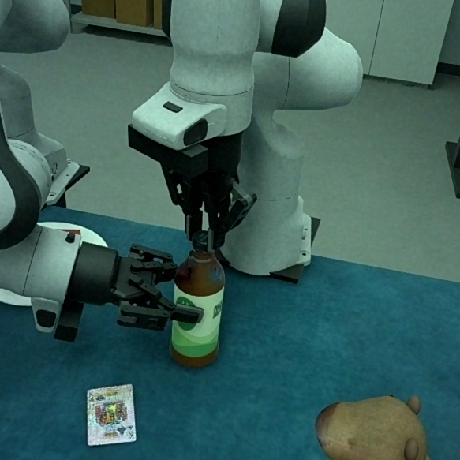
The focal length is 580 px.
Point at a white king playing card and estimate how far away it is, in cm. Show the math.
Pixel: (102, 426)
Edge pixels: (87, 416), (134, 413)
Span in pixels = √((134 − 87)² + (416 − 413)²) = 47 px
Real span ≈ 5.5 cm
Distance from the camera = focal length × real span ÷ span in pixels = 580 × 5.5 ÷ 47 = 67.9 cm
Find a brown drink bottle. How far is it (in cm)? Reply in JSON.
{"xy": [192, 279], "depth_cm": 73.6}
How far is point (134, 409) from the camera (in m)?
0.743
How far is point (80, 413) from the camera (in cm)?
72.9
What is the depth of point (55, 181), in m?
1.158
